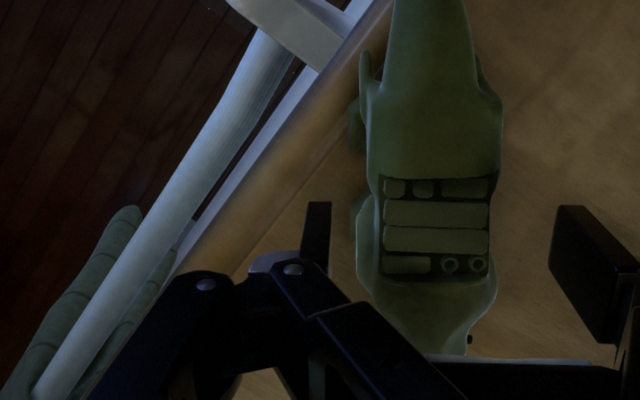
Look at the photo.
**What's the distance from my viewpoint to the spot at pixel (365, 379)?**
8.2 centimeters

**How much extra depth does the spot at pixel (605, 350) have over the spot at pixel (259, 267)?**
10.3 centimeters

**The spot at pixel (477, 67) or the spot at pixel (150, 26), farther from camera?**
the spot at pixel (150, 26)

**In this picture, how far from the camera is the spot at pixel (430, 101)?**
14.4 centimeters

**what depth is the spot at pixel (501, 5) at**
17.9 centimeters

**The spot at pixel (605, 350) is how far from the spot at pixel (501, 5)?**
15.2 centimeters

**Distance between the spot at pixel (365, 379) and the spot at pixel (430, 101) please**
8.4 centimeters

